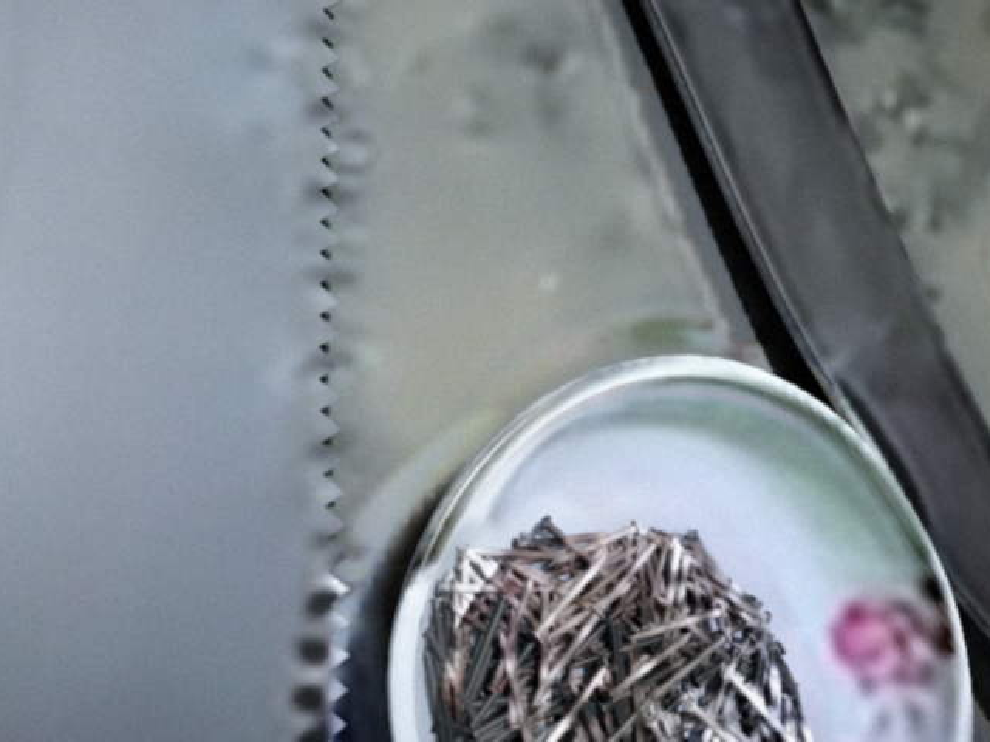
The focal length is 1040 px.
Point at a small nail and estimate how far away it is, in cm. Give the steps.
Position in the image: (591, 623)
Endpoints: (541, 700), (598, 610)
Size in pixels = √((598 − 541)² + (700 − 610)²) = 107 px
Actual size ≈ 1.7 cm
Distance = focal length × actual size / size in pixels = 1040 × 1.7 / 107 = 16.5 cm
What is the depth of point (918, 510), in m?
0.199
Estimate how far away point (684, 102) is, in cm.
19.9
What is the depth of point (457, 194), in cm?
18.6
